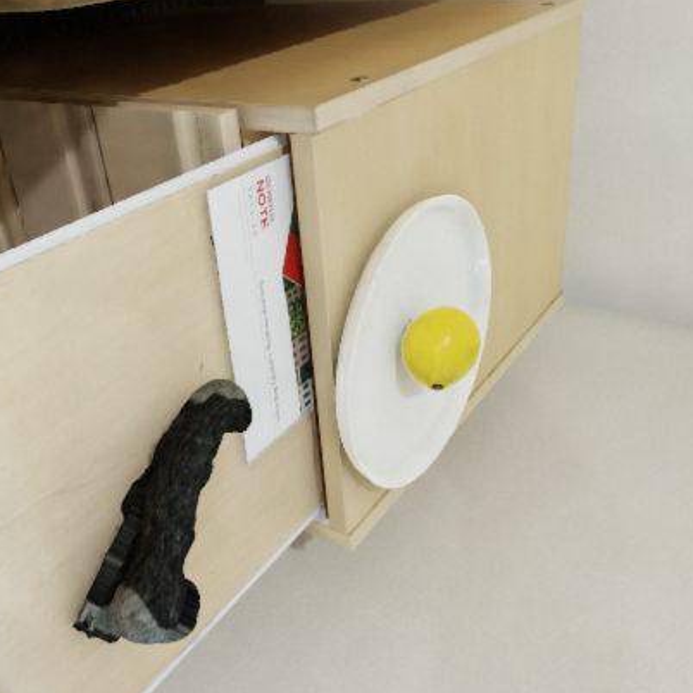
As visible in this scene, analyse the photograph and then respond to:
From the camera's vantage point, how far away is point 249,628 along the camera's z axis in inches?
28.83

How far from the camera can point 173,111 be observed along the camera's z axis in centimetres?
53.1

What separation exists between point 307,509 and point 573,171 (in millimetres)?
741

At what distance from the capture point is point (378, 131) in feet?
1.860

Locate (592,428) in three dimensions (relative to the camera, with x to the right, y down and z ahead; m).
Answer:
(0.306, 0.102, 0.977)

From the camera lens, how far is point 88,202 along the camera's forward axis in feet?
2.098

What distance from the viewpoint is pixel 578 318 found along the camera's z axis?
1.223 meters

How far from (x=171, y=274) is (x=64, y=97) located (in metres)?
0.260

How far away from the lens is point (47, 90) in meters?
0.626

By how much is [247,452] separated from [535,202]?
1.642 ft

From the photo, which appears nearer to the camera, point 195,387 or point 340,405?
point 195,387

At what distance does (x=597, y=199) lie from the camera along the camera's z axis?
1.167 meters

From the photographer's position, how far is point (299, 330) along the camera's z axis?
1.933 feet

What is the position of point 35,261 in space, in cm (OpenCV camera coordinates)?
(-16.0, -4.4, 37.7)

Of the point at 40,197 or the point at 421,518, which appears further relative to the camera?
the point at 421,518

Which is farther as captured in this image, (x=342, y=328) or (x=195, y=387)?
(x=342, y=328)

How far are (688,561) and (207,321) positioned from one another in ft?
1.853
